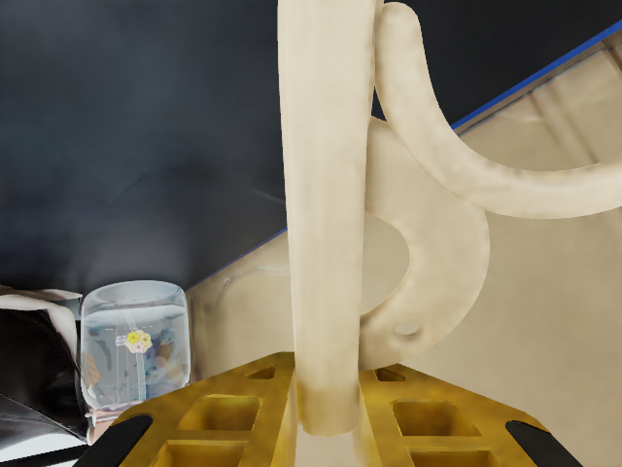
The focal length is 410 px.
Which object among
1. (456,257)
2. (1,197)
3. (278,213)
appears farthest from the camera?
(278,213)

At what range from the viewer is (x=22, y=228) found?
32.5 centimetres

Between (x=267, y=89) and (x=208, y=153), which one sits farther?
(x=208, y=153)

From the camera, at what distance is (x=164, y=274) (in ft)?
1.573

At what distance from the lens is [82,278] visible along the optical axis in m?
0.443

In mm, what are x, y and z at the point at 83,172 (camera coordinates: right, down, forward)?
(-152, -41, 275)

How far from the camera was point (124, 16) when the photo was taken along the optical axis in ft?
0.588

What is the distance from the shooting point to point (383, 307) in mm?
68

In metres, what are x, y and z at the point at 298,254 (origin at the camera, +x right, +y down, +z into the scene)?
(-0.002, 0.003, 0.061)

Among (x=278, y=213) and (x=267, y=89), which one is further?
(x=278, y=213)

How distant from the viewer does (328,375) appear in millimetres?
72

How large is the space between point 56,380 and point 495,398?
0.429m

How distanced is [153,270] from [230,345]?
4.97 inches

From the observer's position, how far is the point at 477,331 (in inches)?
11.30

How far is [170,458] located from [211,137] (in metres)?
0.233

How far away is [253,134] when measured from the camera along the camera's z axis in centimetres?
27.1

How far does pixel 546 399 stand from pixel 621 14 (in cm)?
23.0

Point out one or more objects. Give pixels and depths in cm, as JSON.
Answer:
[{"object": "beige folding hanger", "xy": [428, 179], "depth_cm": 5.6}, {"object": "clear jar", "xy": [122, 373], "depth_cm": 42.7}]
